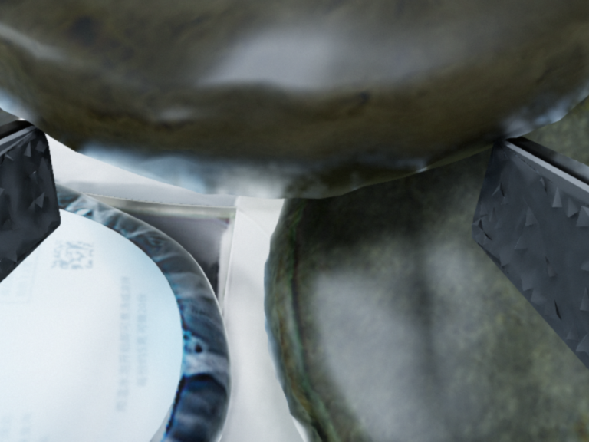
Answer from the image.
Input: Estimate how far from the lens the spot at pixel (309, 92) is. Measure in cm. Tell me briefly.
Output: 6.7cm.
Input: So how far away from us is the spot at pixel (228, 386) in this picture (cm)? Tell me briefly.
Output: 20.6cm.
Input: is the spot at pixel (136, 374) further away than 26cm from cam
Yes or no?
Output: No
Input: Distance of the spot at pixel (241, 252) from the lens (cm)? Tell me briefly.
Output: Somewhere near 26.2cm.
